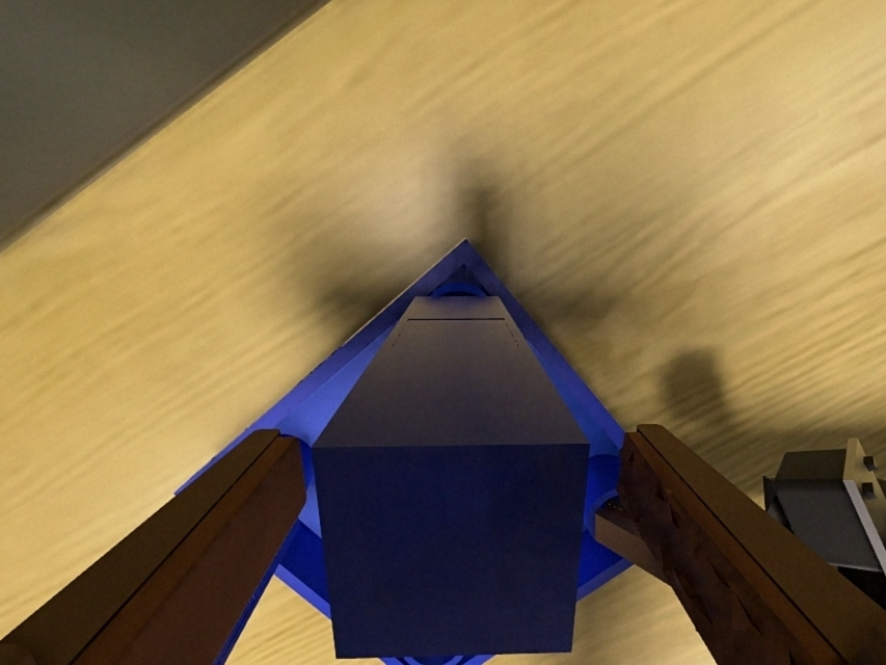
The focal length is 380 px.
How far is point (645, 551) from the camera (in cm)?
14.6
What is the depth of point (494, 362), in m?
0.07
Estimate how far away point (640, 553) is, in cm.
14.8
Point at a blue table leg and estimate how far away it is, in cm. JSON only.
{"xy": [451, 486], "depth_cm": 4.1}
